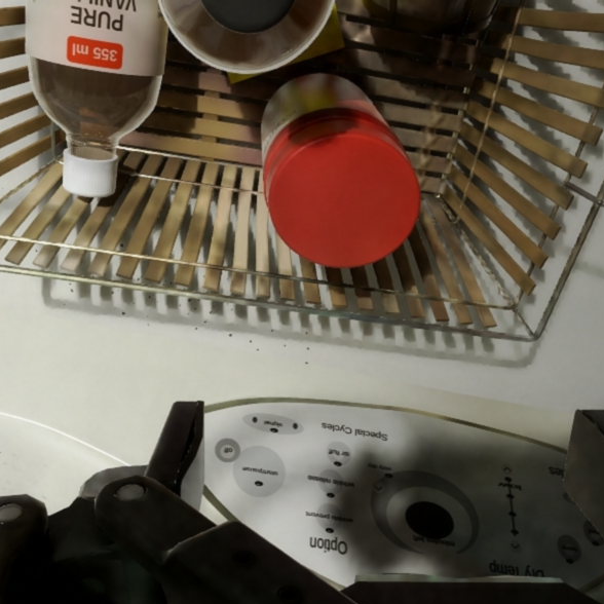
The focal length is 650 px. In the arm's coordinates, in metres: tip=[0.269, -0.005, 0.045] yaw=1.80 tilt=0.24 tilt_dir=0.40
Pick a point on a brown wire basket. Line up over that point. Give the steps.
Brown wire basket: at (438, 48)
Spot straight below the gripper: (328, 224)
Gap right in the picture ≈ 0.072 m
Gap up in the picture ≈ 0.052 m
Picture right, in the arm's axes = (cos(yaw), sin(yaw)) = (cos(1.80), sin(1.80)) = (-0.227, 0.974)
Picture up, in the arm's axes = (-sin(yaw), cos(yaw)) = (-0.974, -0.227)
Move = gap right × picture right + gap up × picture up = 0.072 × (-0.227, 0.974) + 0.052 × (-0.974, -0.227) = (-0.067, 0.058) m
New position = tip + move = (0.269, -0.005) + (-0.067, 0.058) = (0.202, 0.053) m
Distance to move = √((-0.067)² + 0.058²) = 0.089 m
Lined up before moving (within 0.02 m)? 0.089 ≥ 0.02, so no
